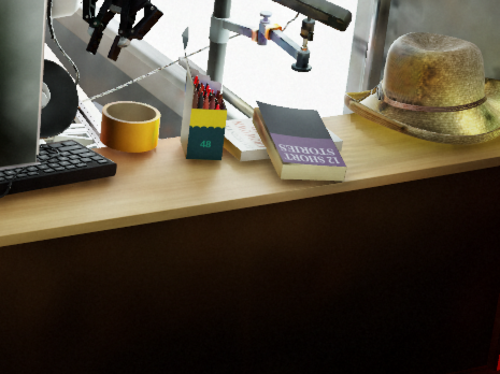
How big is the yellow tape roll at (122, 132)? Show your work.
Actual size ~ 8.9 cm
Edge pixels: (101, 124), (159, 129)
Apparent size = sqrt((159 - 101)**2 + (129 - 124)**2) = 58 px
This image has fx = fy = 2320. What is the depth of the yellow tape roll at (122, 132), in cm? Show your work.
Distance from the camera = focal length * actual size / apparent size = 2320 * 8.9 / 58 = 356.0 cm
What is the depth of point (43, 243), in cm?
336.3
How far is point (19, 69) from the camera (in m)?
3.137
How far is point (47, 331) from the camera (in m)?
3.434
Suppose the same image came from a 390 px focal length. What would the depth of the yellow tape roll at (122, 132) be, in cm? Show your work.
Distance from the camera = focal length * actual size / apparent size = 390 * 8.9 / 58 = 59.8 cm
